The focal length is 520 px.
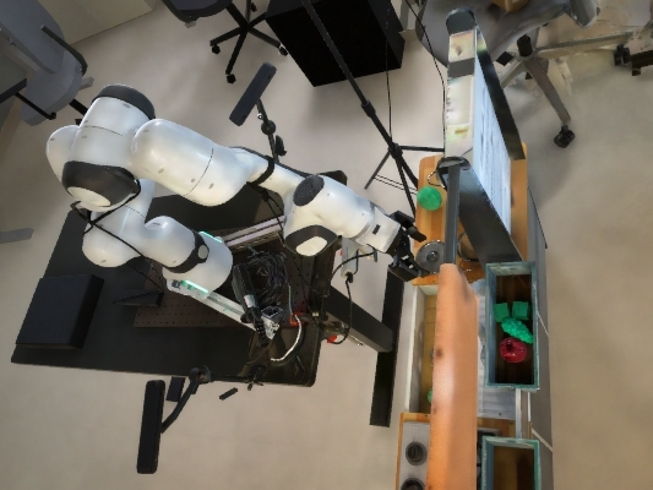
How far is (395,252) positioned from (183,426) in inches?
62.32

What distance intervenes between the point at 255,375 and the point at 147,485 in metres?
1.28

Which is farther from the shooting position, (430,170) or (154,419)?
(430,170)

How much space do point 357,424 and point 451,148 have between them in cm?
126.7

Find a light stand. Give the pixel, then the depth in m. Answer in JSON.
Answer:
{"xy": [371, 110], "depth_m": 1.648}

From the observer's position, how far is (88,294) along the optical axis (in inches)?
67.22

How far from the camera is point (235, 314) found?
1.36m

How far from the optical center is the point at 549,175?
1940 mm

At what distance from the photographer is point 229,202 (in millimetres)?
1638

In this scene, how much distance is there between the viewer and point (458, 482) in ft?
2.28

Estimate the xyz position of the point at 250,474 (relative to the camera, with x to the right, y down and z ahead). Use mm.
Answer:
(-289, 877, 1992)

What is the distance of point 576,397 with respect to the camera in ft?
5.21

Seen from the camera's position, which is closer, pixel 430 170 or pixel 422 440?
pixel 422 440

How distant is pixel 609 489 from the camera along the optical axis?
4.769 ft

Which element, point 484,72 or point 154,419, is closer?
point 154,419

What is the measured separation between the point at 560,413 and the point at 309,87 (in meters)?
2.00

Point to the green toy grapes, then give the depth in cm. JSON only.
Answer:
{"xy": [511, 328], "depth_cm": 103.9}

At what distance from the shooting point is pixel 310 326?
1.30m

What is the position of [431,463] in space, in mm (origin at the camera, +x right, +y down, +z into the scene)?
(136, 283, 671)
